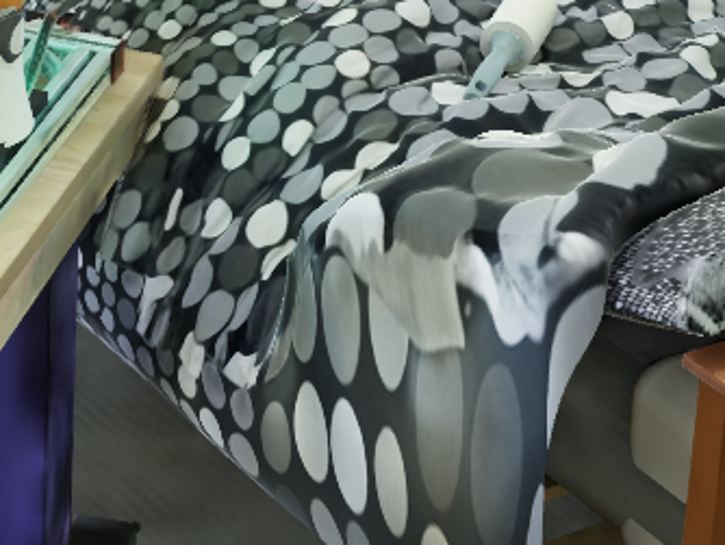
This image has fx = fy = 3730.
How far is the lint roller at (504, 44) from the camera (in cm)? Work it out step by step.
Actual size: about 6.1 cm
Edge pixels: (482, 30), (529, 61)
Apparent size = sqrt((529 - 482)^2 + (61 - 30)^2) = 56 px
Distance from the camera = focal length * actual size / apparent size = 3730 * 6.1 / 56 = 406.3 cm
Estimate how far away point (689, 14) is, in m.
4.270
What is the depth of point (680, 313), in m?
3.279
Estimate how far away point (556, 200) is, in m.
3.407
